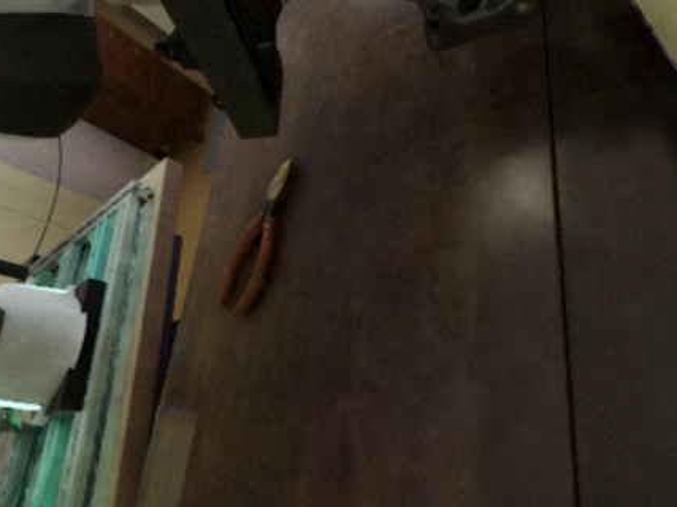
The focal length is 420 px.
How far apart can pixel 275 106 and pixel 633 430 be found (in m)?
0.212

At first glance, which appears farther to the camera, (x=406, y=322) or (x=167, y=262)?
(x=167, y=262)

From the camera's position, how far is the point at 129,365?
1.797 ft

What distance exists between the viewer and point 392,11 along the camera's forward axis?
1.079 ft

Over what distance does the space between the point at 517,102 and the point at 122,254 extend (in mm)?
551

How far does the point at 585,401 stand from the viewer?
16.4cm

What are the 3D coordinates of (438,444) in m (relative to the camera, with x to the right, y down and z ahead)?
(0.046, 0.088, 0.197)

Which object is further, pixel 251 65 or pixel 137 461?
pixel 137 461

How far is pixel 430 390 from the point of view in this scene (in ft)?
0.682

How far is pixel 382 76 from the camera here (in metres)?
0.311

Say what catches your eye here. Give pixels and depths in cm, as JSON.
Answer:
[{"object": "red handled pliers", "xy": [279, 192], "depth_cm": 33.7}]

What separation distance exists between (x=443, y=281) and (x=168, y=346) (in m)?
0.529

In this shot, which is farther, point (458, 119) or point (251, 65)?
point (458, 119)

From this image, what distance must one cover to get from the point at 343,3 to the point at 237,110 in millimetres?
236

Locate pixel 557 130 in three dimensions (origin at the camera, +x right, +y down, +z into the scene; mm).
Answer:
(107, -60, 207)

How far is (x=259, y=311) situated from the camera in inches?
12.59

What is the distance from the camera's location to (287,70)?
1.353ft

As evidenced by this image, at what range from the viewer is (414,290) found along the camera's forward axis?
23.3 cm
